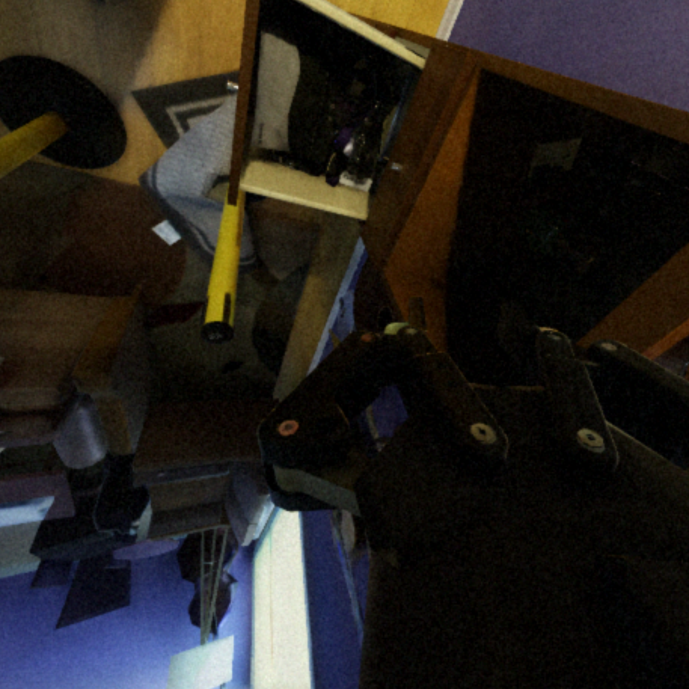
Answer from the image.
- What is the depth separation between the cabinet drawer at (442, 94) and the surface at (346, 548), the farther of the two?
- 92.5 centimeters
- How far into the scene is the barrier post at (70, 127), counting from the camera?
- 117.4 centimeters
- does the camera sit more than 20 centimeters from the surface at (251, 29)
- yes
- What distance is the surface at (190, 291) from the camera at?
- 188.6 centimeters
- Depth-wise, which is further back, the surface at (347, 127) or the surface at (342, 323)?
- the surface at (342, 323)
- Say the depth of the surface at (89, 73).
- 110.4 centimeters
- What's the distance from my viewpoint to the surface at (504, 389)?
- 9.5 centimeters
